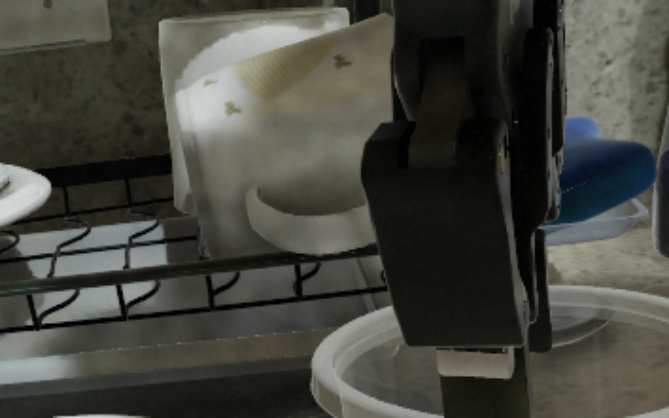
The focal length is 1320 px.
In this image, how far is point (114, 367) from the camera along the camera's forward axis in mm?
534

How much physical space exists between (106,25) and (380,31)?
10.19 inches

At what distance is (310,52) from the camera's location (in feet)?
1.901

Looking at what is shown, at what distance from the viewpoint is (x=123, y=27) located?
78.8cm

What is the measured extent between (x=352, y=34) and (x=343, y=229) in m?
0.100

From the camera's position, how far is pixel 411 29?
0.288 meters

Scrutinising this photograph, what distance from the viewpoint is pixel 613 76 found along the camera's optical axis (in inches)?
32.50

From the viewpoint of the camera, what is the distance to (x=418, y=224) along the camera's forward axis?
0.908ft

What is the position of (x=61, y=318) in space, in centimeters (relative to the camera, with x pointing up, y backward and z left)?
(-5.5, -65.5, 13.7)

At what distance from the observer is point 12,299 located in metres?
0.699

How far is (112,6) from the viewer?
785 millimetres

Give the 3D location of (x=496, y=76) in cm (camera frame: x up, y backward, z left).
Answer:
(2.8, -28.8, -3.4)

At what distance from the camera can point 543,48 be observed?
306mm

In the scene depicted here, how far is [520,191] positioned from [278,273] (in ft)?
1.309

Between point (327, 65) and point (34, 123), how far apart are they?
288mm

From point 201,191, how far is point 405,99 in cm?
28.0

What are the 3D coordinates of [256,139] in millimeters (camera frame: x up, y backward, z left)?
(29, -559, 33)
